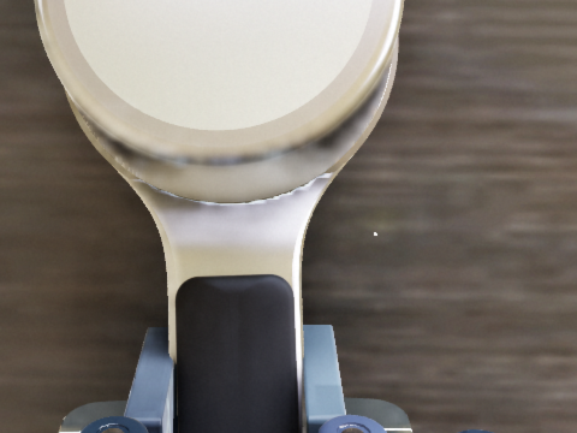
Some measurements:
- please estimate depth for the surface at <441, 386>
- 20.0 cm.
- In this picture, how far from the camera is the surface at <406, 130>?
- 19.2 cm.
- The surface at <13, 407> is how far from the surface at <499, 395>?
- 13.0 cm.
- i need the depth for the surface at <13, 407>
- 19.5 cm.
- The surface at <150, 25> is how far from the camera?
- 12.6 cm.
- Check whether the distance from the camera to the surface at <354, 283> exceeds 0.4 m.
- No.
